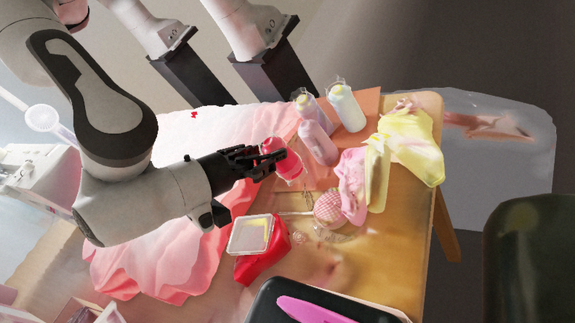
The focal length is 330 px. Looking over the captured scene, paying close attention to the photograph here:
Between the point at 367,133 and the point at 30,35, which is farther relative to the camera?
the point at 367,133

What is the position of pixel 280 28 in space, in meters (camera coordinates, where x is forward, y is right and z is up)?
(0.992, -0.020, 0.414)

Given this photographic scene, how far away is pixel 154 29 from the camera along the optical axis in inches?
51.93

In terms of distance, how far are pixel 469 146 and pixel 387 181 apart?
0.389 m

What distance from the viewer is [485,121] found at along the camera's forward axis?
0.840 meters

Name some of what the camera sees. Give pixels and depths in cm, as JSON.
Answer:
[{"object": "red cylinder", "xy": [298, 173], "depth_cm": 69.8}, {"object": "yellow cloth", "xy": [411, 144], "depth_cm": 62.5}]

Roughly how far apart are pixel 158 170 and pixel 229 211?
13.7cm

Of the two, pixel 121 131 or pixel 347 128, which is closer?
pixel 121 131

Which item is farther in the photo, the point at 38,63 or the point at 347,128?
the point at 347,128

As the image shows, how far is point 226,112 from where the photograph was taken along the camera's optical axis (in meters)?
1.026

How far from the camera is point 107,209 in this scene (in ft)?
1.563

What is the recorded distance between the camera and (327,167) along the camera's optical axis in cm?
73.8

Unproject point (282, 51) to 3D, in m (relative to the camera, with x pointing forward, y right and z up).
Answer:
(1.013, -0.013, 0.347)

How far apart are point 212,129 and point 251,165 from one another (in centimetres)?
37.9

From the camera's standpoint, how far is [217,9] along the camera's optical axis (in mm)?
875

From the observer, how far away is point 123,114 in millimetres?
449

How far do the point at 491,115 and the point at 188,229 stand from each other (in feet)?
2.636

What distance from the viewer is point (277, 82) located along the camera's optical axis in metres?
1.026
